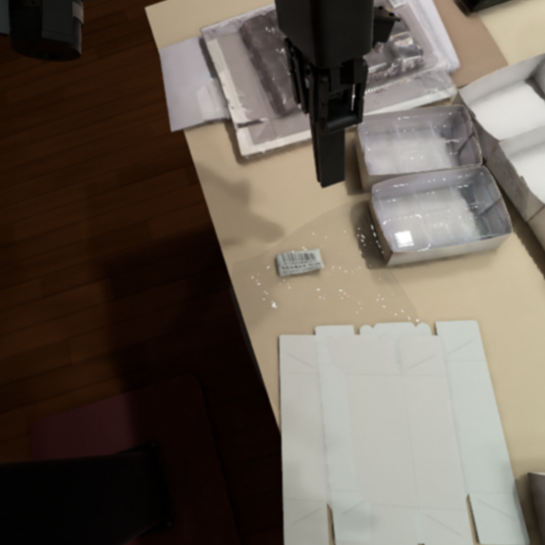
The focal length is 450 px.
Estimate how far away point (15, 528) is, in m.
0.522
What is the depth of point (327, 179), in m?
0.426
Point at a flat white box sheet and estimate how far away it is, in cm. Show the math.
Position in the image: (466, 363)
Edge pixels: (456, 439), (501, 429)
Apparent size = √((501 - 456)² + (439 - 429)²) = 46 px
Actual size ≈ 4.3 cm
Depth = focal length · actual size / apparent size = 450 · 4.3 / 46 = 42.1 cm
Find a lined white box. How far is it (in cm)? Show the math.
Position in the image: (491, 183)
Edge pixels: (374, 224), (504, 203)
Apparent size = √((504 - 374)² + (224 - 203)²) = 132 px
Actual size ≈ 13.7 cm
Depth = focal length · actual size / apparent size = 450 · 13.7 / 132 = 46.7 cm
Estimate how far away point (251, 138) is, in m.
0.586
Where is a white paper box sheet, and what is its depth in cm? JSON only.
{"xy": [405, 426], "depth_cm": 44.3}
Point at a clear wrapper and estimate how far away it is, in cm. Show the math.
Position in the image: (302, 294)
Edge pixels: (245, 342), (386, 265)
Apparent size = √((386 - 245)² + (342 - 265)²) = 161 px
Actual size ≈ 18.0 cm
Depth = focal length · actual size / apparent size = 450 · 18.0 / 161 = 50.3 cm
